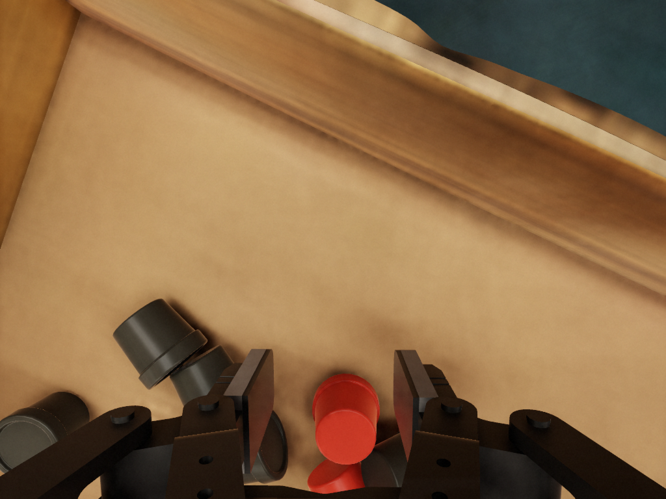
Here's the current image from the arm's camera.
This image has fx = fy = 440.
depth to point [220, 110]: 19cm
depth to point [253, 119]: 19cm
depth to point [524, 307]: 19cm
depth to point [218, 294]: 20cm
